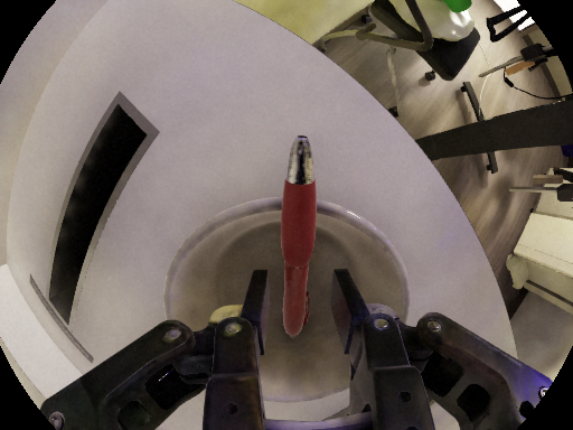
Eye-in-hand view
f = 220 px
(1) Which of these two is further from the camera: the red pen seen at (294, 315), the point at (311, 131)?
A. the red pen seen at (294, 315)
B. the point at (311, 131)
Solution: B.
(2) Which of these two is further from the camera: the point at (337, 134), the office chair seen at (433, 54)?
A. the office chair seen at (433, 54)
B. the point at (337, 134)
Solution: A.
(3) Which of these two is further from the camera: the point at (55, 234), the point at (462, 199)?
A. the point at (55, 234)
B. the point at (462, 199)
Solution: B.
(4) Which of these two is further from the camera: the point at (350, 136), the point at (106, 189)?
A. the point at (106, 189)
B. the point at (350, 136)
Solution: A.
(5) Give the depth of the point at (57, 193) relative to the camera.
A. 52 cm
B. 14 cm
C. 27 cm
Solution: B.
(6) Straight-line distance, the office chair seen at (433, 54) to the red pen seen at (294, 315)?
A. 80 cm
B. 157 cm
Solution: A.
